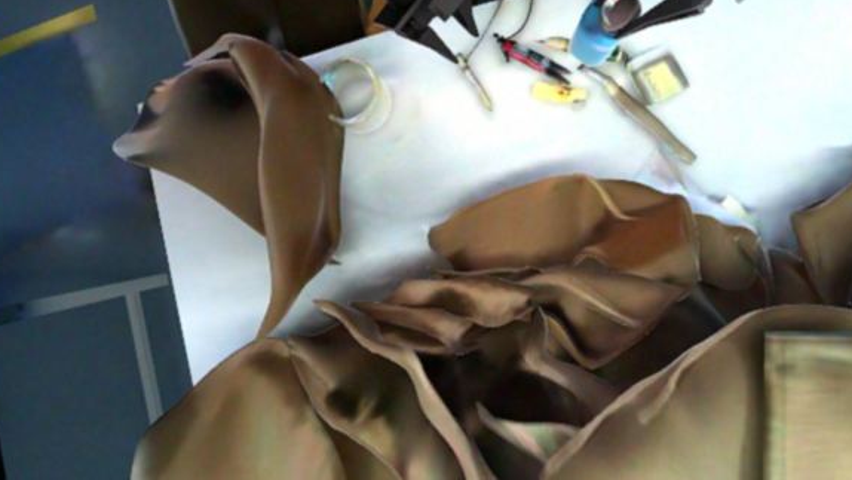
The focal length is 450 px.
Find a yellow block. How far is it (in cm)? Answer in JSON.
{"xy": [554, 89], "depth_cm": 63.9}
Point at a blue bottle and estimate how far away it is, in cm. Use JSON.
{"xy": [618, 14], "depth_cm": 44.1}
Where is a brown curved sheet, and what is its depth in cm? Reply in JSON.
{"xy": [275, 143], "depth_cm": 53.6}
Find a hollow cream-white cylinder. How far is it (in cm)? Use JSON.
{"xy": [346, 66], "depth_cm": 64.3}
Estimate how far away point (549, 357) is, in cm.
48.1
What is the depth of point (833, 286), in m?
0.54
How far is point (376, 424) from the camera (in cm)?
51.9
